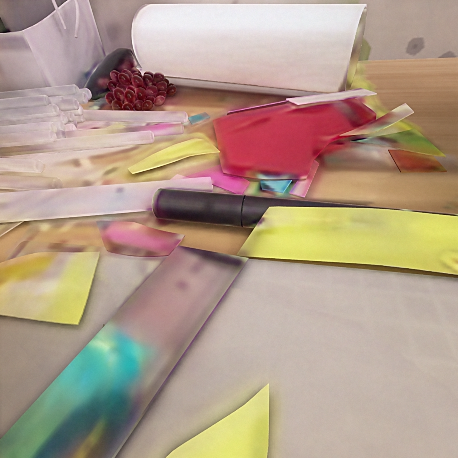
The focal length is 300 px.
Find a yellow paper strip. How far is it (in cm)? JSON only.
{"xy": [357, 239], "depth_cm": 9.8}
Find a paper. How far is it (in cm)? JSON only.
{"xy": [26, 291], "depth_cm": 9.7}
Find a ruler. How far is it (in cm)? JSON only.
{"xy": [98, 423], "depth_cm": 6.8}
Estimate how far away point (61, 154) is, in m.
0.174
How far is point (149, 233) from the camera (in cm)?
11.6
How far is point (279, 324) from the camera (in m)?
0.086
